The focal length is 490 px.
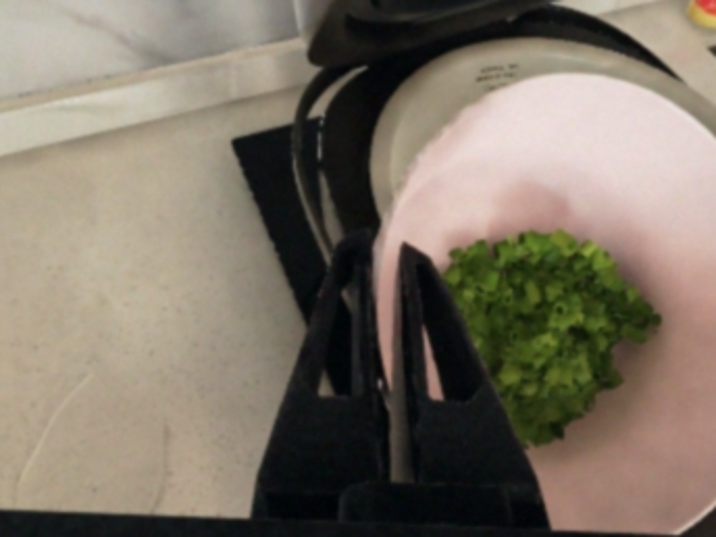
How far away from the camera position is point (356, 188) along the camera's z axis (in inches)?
10.72

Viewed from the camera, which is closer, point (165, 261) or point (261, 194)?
point (165, 261)

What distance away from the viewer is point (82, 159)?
460 mm

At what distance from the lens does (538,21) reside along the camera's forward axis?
354mm

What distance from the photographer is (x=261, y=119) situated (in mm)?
504

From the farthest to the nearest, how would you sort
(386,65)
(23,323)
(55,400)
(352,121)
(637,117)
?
(23,323) > (55,400) > (386,65) > (352,121) > (637,117)

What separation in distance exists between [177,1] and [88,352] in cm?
30.4

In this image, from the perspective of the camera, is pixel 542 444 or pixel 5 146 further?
pixel 5 146

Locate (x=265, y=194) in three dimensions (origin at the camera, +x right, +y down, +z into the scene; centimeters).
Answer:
(-8.6, -6.8, 45.4)

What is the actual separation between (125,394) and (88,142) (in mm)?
256

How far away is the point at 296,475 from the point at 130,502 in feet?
1.08

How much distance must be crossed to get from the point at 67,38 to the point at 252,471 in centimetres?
38.4

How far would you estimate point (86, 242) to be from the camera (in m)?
0.42

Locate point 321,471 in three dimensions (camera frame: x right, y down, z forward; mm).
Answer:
(-5, 27, 65)

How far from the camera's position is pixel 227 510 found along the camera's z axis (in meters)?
0.33

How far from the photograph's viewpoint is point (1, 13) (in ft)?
1.24

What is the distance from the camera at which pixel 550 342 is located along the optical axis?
154 mm

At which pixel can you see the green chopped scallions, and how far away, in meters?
(521,348), 0.154 meters
